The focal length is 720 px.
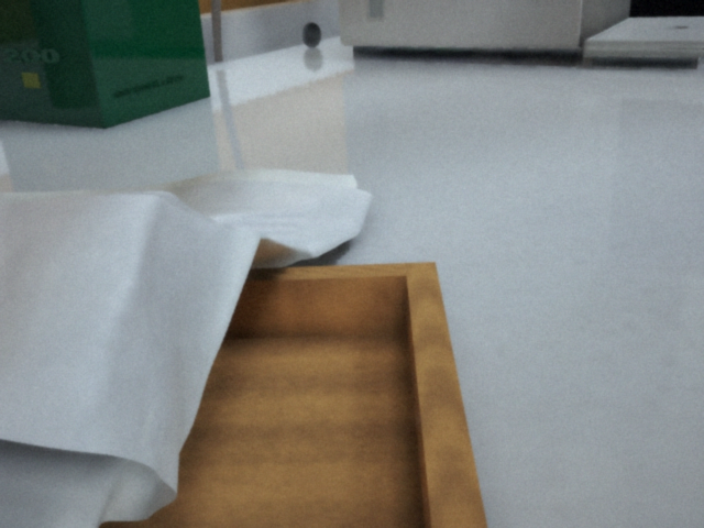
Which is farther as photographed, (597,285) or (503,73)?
(503,73)

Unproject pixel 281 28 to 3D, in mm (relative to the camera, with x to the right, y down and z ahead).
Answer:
(-82, -273, 834)

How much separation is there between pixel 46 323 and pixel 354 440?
65 millimetres

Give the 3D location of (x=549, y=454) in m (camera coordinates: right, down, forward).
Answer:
(0.043, 0.041, 0.155)

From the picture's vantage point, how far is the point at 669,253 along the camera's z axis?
0.249 metres

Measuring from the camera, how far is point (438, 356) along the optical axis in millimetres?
147

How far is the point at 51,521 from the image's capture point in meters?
0.112

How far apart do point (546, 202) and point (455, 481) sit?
0.210 metres

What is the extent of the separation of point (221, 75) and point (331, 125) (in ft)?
0.860

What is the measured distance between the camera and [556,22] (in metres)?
0.604

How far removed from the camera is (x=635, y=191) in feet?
1.018

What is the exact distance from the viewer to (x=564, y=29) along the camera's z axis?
1.977 ft

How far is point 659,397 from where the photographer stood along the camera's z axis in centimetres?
17.2

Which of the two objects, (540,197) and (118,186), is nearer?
(540,197)

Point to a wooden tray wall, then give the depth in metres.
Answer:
[450,482], 0.113 metres

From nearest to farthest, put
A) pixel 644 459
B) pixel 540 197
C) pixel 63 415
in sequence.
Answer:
pixel 63 415 → pixel 644 459 → pixel 540 197

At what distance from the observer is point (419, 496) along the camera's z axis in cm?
13.4

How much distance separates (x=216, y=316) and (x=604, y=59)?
562mm
